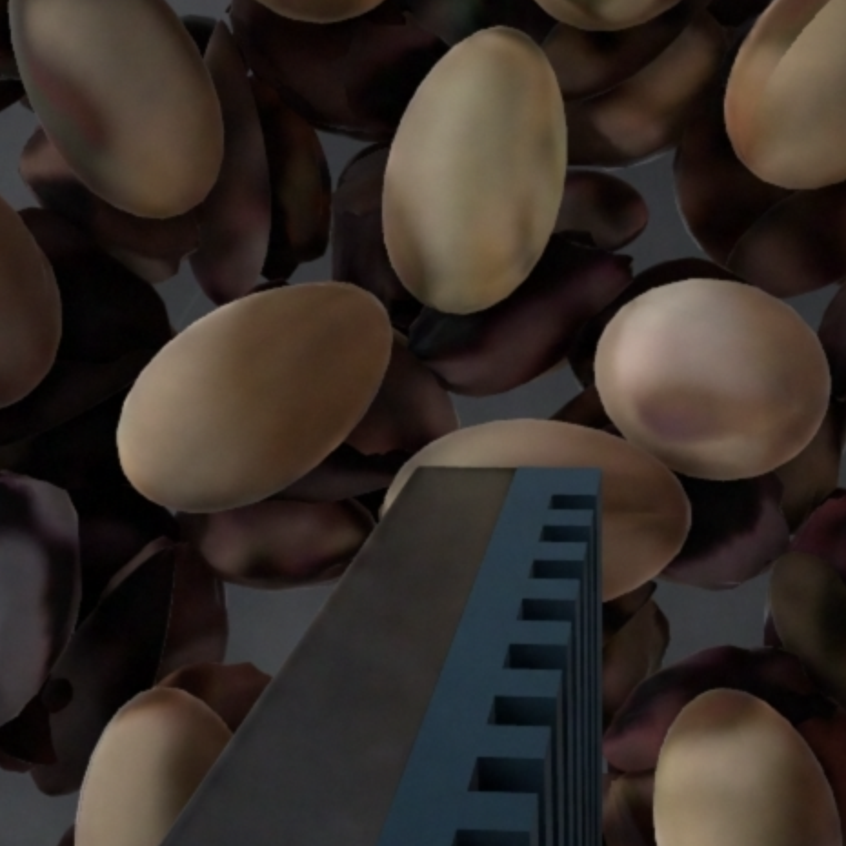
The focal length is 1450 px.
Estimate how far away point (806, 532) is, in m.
0.101
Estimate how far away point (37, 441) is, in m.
0.108
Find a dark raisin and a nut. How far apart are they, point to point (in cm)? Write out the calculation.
Dark raisin: pixel (19, 626), depth ≈ 9.5 cm
Nut: pixel (734, 754), depth ≈ 8.7 cm
Difference across the image ≈ 4.7 cm
Depth difference = 9.5 - 8.7 = 0.8 cm
Straight-line distance = sqrt(difference across the image^2 + depth difference^2) = sqrt(4.7^2 + 0.8^2) = 4.8 cm
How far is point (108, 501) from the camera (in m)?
0.109
